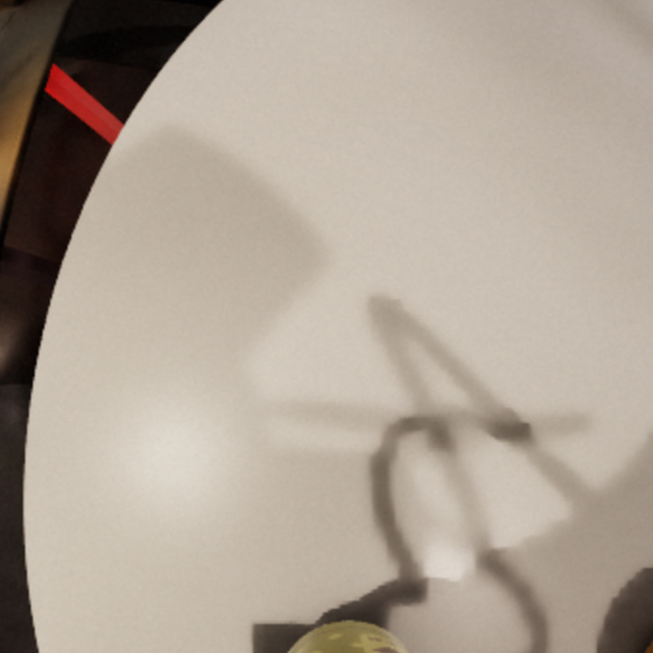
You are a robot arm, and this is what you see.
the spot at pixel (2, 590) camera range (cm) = 74.8
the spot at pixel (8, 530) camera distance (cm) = 78.2
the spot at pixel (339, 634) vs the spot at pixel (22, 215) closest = spot at pixel (339, 634)
